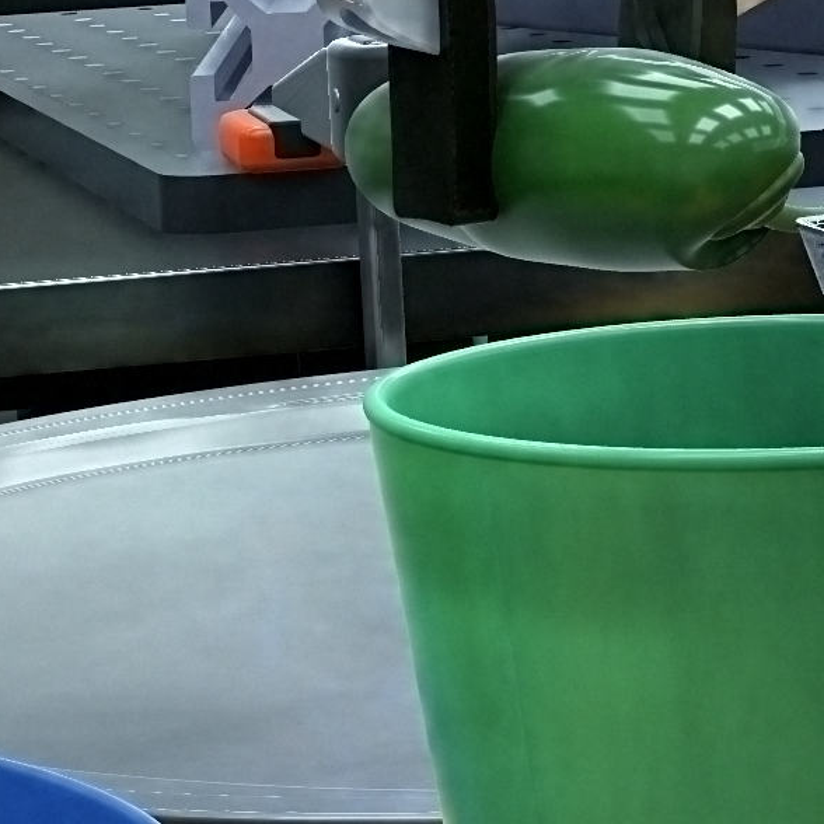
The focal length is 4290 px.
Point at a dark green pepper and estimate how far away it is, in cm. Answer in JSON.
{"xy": [711, 164], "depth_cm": 54.7}
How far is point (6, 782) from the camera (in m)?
0.516
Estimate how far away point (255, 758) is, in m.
0.594
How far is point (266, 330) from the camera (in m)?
0.876
